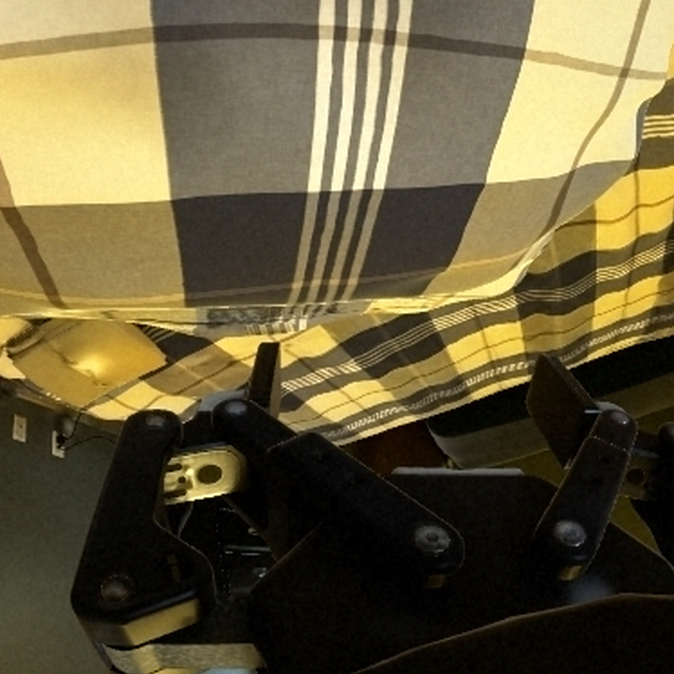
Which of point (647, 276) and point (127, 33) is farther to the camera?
point (647, 276)

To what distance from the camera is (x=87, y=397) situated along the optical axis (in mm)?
759

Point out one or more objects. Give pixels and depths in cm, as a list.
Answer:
- tan rectangular slab (78, 355): 65.7 cm

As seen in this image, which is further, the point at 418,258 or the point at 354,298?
the point at 354,298

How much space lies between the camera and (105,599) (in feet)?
0.200

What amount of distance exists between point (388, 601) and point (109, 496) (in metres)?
0.054

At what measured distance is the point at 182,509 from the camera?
110 millimetres

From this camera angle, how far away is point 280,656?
0.196ft

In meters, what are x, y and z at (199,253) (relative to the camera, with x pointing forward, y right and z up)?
(0.239, -0.068, 0.043)

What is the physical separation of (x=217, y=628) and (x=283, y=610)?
0.013 m

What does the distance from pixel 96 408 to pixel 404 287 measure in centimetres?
71.9

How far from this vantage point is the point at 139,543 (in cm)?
7.2

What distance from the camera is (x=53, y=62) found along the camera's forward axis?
0.458 ft

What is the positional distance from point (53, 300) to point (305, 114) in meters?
0.175

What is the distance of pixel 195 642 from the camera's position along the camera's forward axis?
65 mm

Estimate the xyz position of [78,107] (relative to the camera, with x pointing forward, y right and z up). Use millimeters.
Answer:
(157, -95, 90)

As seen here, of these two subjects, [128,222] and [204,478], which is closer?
[204,478]

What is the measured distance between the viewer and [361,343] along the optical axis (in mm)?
858
